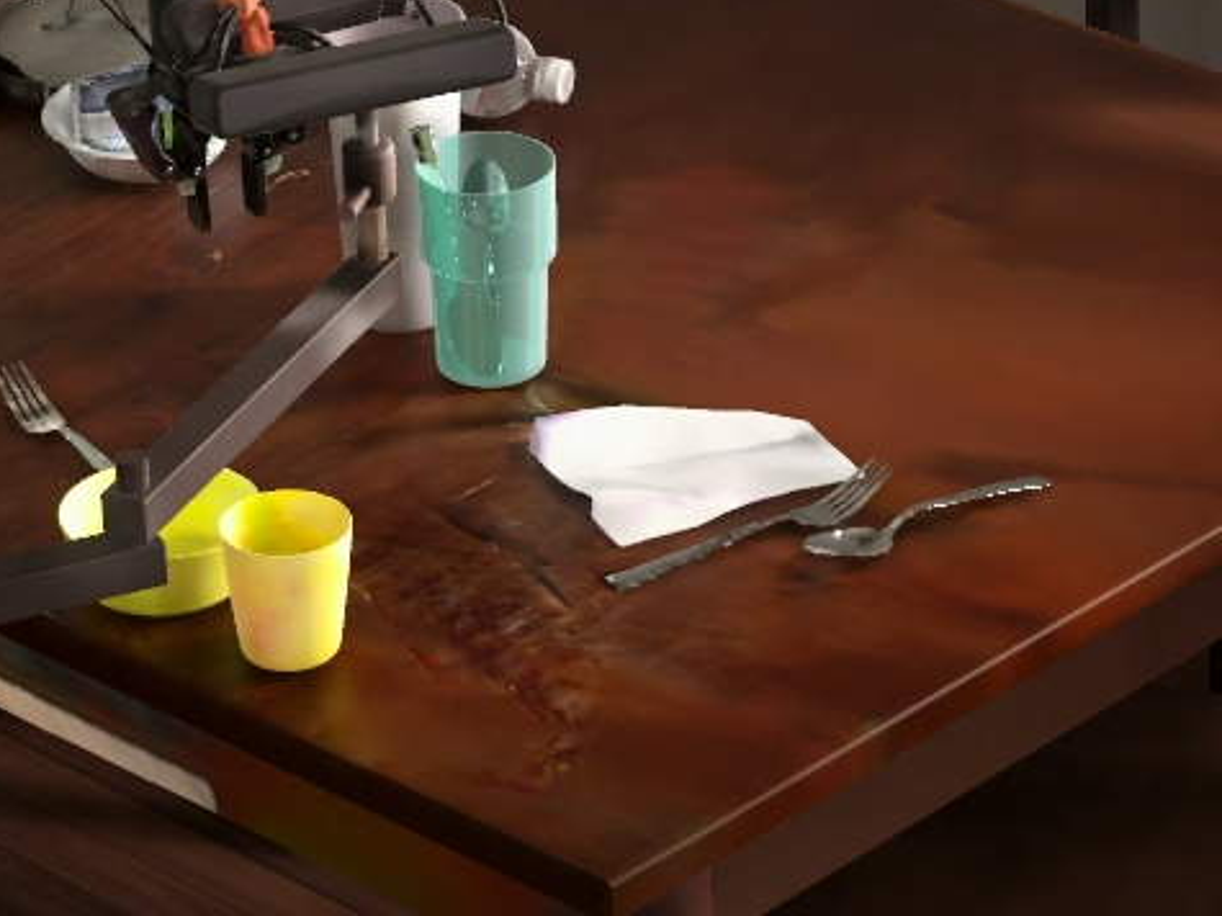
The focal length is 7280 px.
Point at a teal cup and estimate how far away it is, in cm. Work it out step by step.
Position in the image: (484, 238)
Endpoints: (484, 131), (484, 388)
Size in the image = 388 − 131 = 257 px
Actual size ≈ 15.7 cm
Depth = focal length × actual size / size in the image = 7280 × 15.7 / 257 = 444.7 cm
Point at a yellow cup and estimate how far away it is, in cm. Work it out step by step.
Position in the image: (284, 616)
Endpoints: (285, 492), (285, 671)
Size in the image = 671 − 492 = 179 px
Actual size ≈ 10.5 cm
Depth = focal length × actual size / size in the image = 7280 × 10.5 / 179 = 427.0 cm
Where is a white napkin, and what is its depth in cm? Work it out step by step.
Position in the image: (683, 485)
Endpoints: (566, 484), (828, 441)
Size in the image = √((828 − 566)² + (484 − 441)²) = 266 px
Actual size ≈ 16.5 cm
Depth = focal length × actual size / size in the image = 7280 × 16.5 / 266 = 451.6 cm
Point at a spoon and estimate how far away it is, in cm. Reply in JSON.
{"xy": [857, 549], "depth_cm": 427.0}
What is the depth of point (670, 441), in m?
4.395
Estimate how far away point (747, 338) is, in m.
4.510
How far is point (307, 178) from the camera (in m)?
4.730
